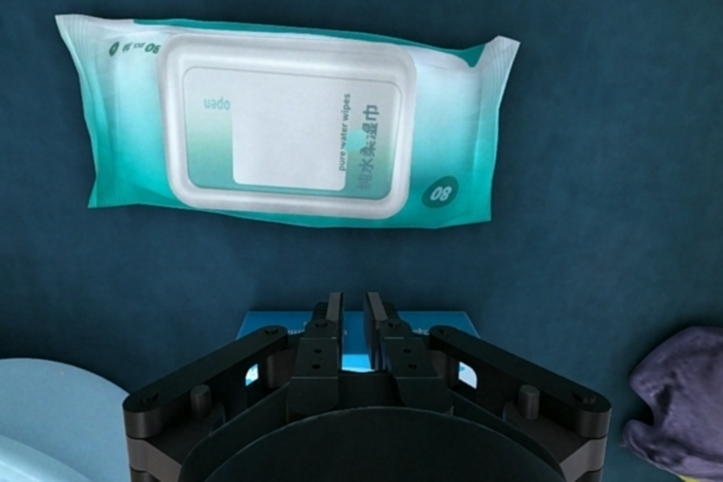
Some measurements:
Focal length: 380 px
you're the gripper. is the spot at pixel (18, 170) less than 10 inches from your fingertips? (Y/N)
Y.
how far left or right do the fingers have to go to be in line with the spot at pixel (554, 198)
5 inches to the right.
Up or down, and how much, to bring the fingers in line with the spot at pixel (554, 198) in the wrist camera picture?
2 inches up.
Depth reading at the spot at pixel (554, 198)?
9 inches.
